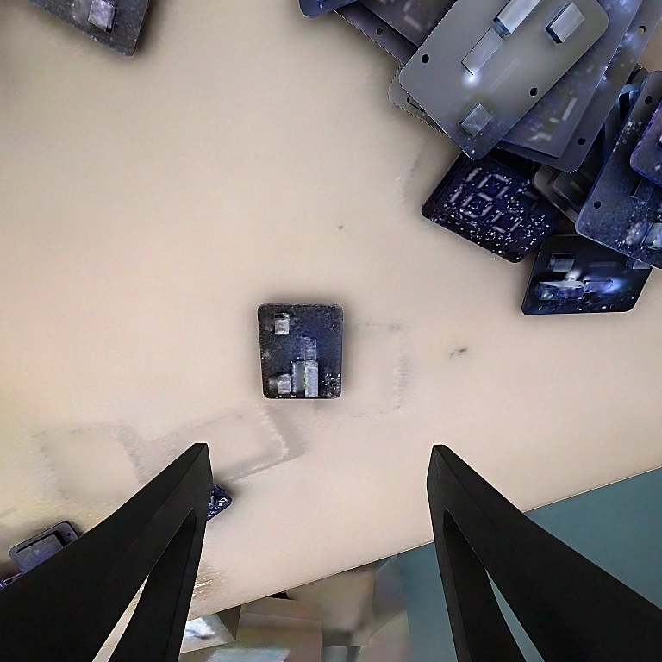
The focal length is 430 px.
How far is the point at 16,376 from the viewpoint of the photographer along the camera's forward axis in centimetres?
18.3

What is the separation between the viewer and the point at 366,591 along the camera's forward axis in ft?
3.869

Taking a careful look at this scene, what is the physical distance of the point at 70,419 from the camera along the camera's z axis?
0.194m

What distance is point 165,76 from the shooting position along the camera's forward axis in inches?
5.25

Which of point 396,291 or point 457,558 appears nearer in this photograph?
point 457,558

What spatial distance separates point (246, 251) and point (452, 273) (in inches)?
3.09

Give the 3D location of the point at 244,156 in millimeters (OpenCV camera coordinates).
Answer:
(-29, -59, 144)

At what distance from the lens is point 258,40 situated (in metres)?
0.129

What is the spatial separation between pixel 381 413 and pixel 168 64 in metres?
0.153

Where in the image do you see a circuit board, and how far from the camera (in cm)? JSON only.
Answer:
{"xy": [505, 48], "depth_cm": 11.1}

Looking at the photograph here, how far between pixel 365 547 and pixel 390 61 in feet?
0.751

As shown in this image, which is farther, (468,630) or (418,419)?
(418,419)

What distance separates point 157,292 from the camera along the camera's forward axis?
0.166 metres

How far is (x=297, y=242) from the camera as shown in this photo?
15.8 cm

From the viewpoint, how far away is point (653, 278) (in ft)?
0.549

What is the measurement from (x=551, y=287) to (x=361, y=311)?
70 mm

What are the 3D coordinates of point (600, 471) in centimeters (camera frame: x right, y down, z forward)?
(13.4, 7.0, 21.4)
